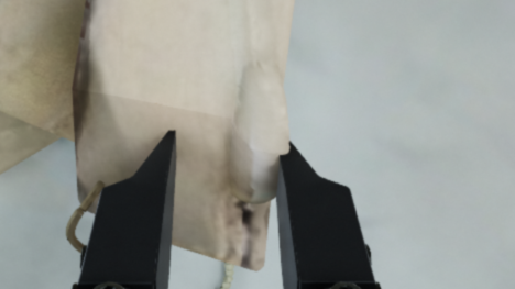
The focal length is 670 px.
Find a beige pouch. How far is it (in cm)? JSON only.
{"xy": [205, 24], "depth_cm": 15.9}
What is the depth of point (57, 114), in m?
0.233
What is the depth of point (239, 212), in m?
0.170
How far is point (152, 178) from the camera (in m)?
0.135
